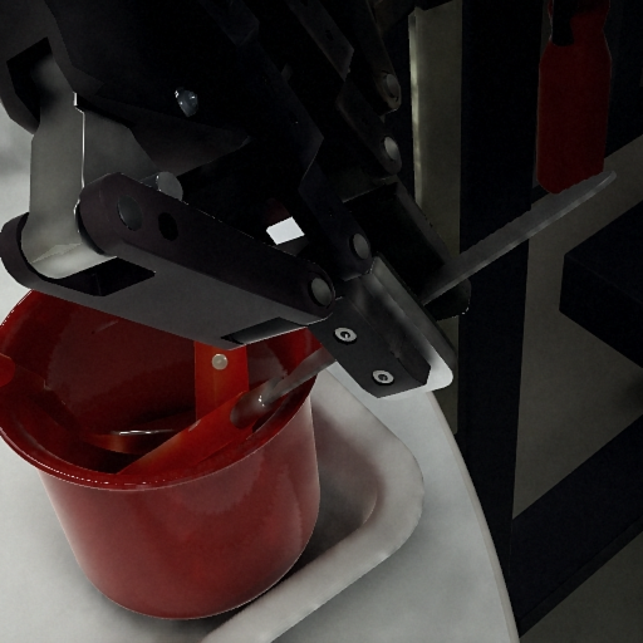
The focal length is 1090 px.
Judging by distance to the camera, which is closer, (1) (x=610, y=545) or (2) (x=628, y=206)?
(1) (x=610, y=545)

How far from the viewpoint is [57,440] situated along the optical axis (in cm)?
33.2

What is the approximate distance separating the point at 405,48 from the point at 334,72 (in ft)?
1.14

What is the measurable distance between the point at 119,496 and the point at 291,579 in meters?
0.06

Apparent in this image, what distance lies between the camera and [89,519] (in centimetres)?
29.2

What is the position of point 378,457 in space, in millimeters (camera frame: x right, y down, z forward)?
(18, 42, 336)

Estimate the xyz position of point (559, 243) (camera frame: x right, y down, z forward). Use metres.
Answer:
(0.331, -0.109, 1.517)

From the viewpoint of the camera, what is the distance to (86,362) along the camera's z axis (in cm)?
33.7

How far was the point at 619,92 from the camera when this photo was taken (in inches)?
61.74

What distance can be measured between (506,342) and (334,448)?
0.36 meters

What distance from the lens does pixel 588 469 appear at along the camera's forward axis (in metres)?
1.09

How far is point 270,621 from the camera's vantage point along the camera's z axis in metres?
0.30

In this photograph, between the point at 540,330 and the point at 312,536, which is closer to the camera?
the point at 312,536

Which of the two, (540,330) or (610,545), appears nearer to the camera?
(610,545)

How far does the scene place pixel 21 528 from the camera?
0.36 metres

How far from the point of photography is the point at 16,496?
0.36m

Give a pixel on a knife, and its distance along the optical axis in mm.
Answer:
(226, 423), 287 mm

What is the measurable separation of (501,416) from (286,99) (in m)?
0.56
